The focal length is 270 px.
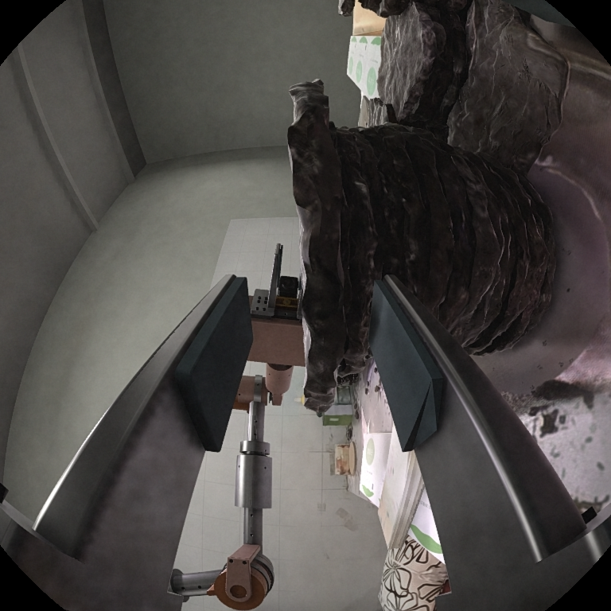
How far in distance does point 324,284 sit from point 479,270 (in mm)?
102

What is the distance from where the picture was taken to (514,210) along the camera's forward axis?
0.464 feet

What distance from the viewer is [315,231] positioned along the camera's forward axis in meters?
0.067

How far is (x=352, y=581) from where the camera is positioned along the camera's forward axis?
80.1 centimetres

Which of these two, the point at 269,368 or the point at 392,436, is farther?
the point at 269,368

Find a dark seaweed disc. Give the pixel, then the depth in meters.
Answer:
(398, 247), 0.131 meters

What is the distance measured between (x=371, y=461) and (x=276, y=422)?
88.1cm

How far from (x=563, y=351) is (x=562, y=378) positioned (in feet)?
0.069

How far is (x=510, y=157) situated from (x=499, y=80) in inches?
3.06

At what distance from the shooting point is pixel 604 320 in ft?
0.315

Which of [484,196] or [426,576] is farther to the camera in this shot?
[426,576]

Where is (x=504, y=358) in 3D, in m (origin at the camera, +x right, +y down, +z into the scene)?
(0.199, 0.053, 0.212)

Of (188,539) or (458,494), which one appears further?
(188,539)

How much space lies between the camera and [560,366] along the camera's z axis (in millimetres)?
136

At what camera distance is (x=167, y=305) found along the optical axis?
173.6cm

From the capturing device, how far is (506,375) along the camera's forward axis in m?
0.206

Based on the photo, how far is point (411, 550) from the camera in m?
0.533

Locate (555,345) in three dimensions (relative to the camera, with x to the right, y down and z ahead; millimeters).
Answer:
(198, 32, 144)
